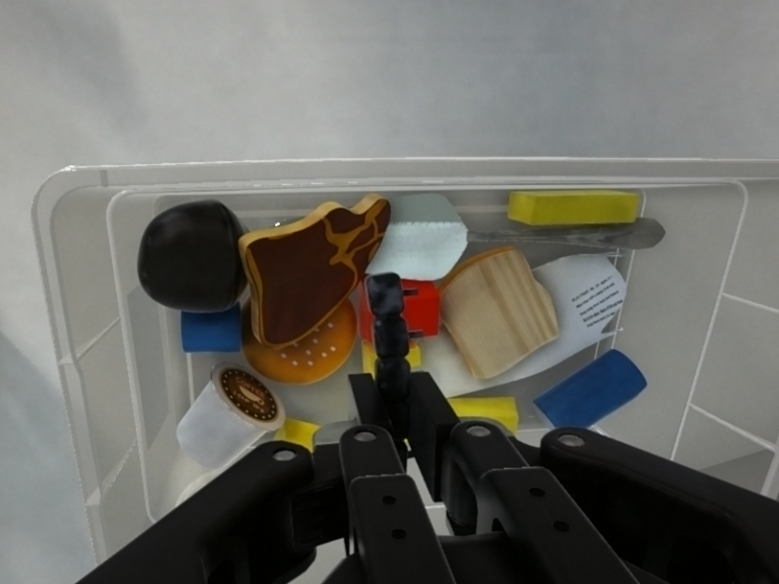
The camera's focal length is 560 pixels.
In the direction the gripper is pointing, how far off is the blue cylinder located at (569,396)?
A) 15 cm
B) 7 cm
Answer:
A)
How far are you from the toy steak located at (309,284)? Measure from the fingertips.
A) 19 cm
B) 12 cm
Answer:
B)
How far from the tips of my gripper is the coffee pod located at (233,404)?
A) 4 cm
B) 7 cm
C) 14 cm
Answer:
C)
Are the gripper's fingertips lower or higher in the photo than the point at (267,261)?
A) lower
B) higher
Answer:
A)
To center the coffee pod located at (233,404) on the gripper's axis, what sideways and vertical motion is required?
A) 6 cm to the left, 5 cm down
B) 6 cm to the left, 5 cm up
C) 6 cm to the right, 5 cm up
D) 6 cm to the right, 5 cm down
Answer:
A)
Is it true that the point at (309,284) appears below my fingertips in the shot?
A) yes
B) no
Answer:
B)
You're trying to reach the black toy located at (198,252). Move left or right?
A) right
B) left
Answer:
B)
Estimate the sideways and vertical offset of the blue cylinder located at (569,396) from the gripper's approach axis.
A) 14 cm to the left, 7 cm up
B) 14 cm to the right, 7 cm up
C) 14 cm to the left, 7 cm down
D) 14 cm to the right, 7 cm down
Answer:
D)
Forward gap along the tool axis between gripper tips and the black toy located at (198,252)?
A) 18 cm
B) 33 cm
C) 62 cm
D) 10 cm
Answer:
D)
